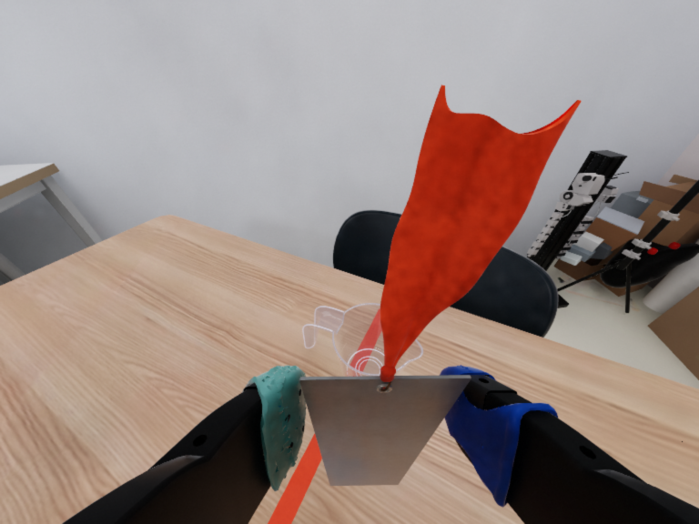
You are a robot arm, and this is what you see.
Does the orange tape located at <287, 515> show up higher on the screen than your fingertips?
No.
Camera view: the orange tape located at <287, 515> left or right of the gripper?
Aligning the TCP with the orange tape located at <287, 515> requires a shift to the left.
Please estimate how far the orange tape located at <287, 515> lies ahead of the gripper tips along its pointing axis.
For the fingertips to be even with the orange tape located at <287, 515>, the arm must advance 8.5 centimetres.
